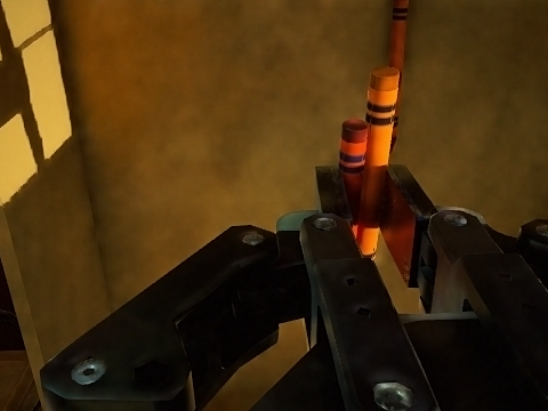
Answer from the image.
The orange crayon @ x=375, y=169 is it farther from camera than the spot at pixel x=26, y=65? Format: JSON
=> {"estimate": false}
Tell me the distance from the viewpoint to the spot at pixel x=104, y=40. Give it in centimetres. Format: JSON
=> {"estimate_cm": 30.6}
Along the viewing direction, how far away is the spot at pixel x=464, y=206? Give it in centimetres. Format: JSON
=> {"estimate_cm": 35.8}
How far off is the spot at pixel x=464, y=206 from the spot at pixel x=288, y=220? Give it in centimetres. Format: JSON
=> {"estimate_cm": 24.8}
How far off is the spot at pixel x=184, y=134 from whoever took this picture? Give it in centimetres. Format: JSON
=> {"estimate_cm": 33.1}
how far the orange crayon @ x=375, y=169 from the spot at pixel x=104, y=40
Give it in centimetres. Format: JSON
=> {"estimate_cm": 20.8}
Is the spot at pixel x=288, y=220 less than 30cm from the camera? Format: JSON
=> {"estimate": true}
